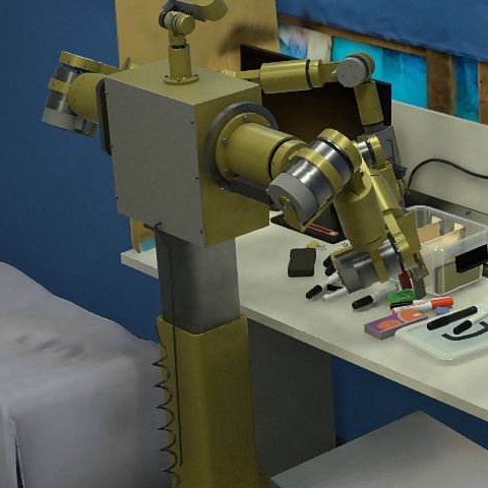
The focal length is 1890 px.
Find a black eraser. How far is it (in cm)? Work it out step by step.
Position in the image: (299, 260)
Edge pixels: (288, 262), (314, 262)
Apparent size = 314 − 288 = 26 px
True size ≈ 5.9 cm
Depth = focal length × true size / apparent size = 1890 × 5.9 / 26 = 428.9 cm
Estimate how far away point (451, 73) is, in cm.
432.1
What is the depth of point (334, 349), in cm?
390.9
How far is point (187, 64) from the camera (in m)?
3.683
